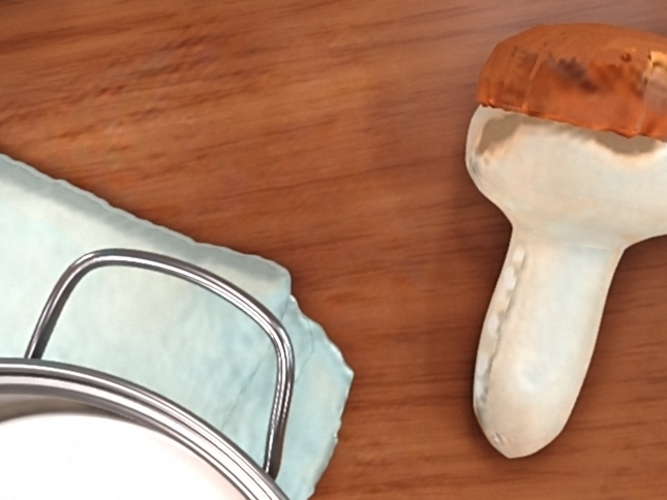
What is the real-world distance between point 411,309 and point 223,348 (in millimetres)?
42

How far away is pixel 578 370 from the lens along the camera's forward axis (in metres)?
0.217

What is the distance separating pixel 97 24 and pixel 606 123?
0.126 meters

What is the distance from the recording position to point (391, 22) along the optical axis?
251mm

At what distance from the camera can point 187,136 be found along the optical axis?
251 mm

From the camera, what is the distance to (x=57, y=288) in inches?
5.90

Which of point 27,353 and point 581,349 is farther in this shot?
point 581,349

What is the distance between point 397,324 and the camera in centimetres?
24.0

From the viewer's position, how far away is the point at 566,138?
7.85 inches

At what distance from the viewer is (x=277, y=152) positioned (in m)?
0.249

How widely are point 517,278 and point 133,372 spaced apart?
86 mm

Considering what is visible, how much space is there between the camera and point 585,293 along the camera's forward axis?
0.214m

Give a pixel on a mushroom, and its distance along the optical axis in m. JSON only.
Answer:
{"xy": [607, 153], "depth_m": 0.197}

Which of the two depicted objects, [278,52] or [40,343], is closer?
[40,343]

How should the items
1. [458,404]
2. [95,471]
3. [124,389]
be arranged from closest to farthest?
[124,389], [95,471], [458,404]

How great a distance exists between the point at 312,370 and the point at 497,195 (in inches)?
2.29

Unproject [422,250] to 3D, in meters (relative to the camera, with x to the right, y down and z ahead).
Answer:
(0.020, 0.000, 0.242)

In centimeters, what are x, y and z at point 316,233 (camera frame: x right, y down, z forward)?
(-0.4, -0.4, 24.5)
